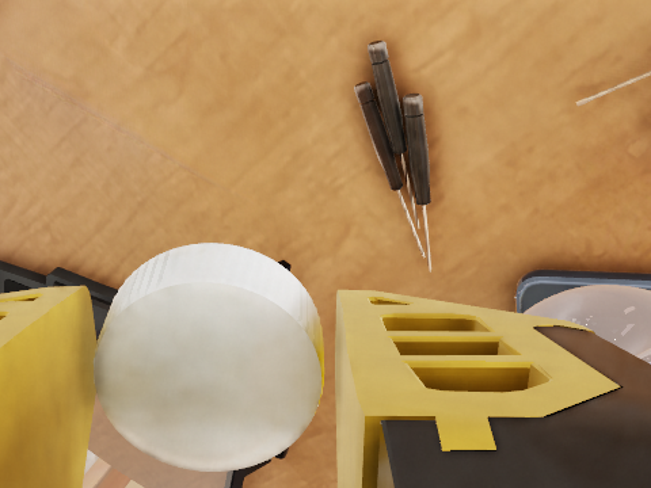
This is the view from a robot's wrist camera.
Please tell me the depth of pixel <50, 307> as seen from the camera. Use millimeters. ~102 millimeters
Tell me if the white bottle cap at <235, 330> is beyond 55 millimeters from the camera. (yes/no) Yes
Say which is nearer to the lens: pixel <23, 441> or pixel <220, 328>. Pixel <23, 441>
Which of pixel <579, 273> or pixel <223, 374> is the shorter distance from the camera? Pixel <223, 374>
What's the distance from my viewpoint to pixel <44, 92> (millimeters)? ~434 millimeters
Tell me the distance from the camera to pixel <63, 292>. Use millimeters. ~113 millimeters
